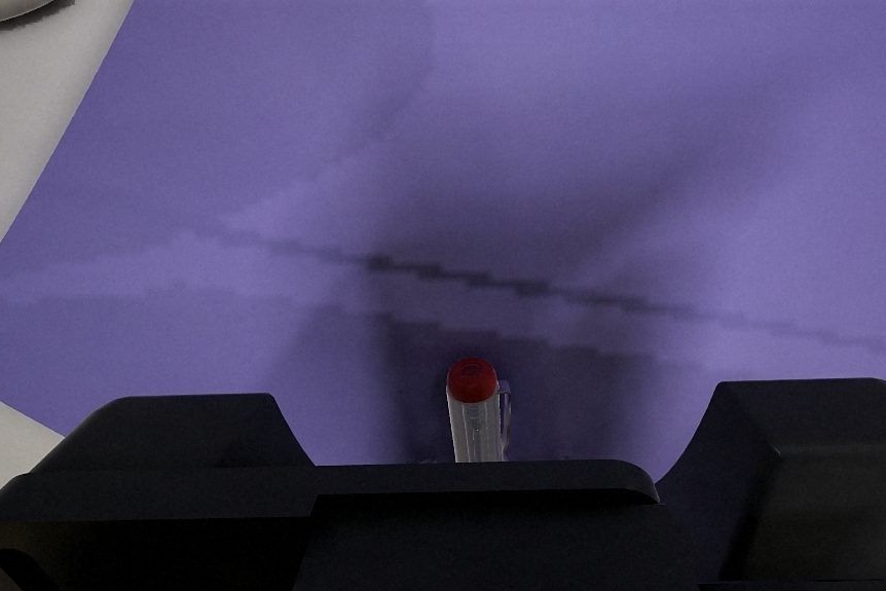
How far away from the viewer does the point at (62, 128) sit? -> 110 mm or so.
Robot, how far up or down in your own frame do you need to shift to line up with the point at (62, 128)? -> Should be 108 mm up.
